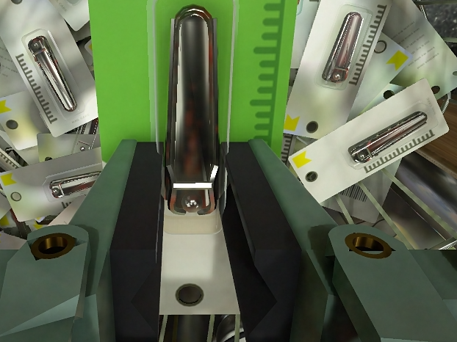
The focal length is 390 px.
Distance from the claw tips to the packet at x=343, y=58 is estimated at 217 mm.
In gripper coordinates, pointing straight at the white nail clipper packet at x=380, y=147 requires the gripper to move down.
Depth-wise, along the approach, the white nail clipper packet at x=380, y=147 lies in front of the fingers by 181 mm.
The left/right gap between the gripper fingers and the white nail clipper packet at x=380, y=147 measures 155 mm right.
